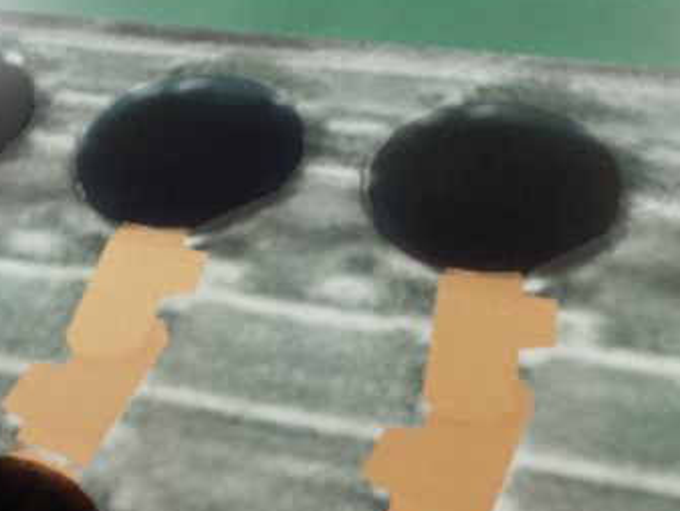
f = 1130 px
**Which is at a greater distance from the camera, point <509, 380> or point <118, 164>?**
point <118, 164>

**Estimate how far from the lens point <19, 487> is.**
about 0.153 m

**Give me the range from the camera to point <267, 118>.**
about 0.204 m

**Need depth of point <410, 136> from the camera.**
about 0.198 m

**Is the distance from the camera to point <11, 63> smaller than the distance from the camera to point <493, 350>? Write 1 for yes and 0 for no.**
0

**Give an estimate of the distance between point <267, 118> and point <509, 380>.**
about 0.072 m

